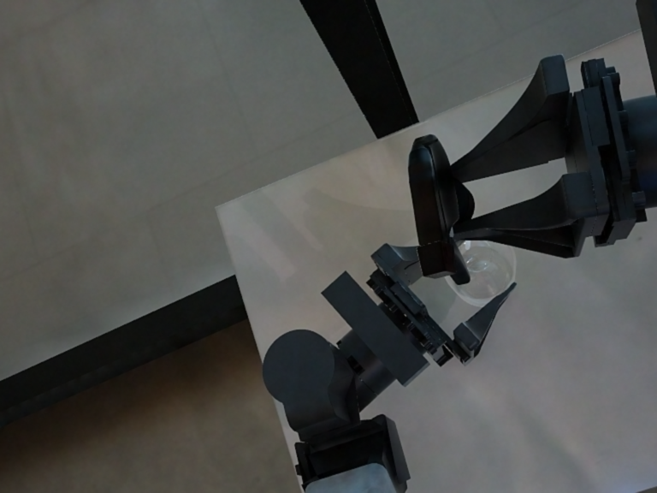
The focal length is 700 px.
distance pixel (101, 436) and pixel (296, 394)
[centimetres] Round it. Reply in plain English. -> Looks like 122 centimetres.
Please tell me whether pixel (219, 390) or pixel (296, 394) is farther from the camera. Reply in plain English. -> Pixel (219, 390) is deeper.
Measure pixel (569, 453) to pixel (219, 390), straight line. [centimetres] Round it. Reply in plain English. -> Around 100 centimetres, point to point.
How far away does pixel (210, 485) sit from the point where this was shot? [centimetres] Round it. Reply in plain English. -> About 150 centimetres from the camera.
